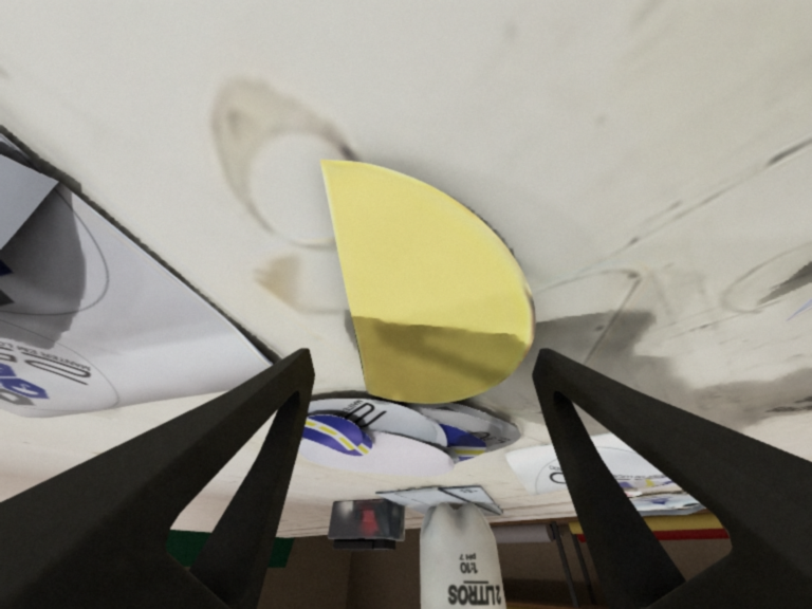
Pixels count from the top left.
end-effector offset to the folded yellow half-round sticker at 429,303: Right 0.002 m, up 0.021 m and forward 0.006 m.
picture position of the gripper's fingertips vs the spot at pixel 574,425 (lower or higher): Higher.
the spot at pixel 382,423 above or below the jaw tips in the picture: Below.
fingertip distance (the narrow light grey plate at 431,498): 0.417 m.
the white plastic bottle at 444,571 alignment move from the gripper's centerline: Right 0.045 m and down 0.427 m.
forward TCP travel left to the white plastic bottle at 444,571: 0.057 m.
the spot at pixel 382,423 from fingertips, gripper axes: Left 0.023 m, down 0.094 m and forward 0.042 m.
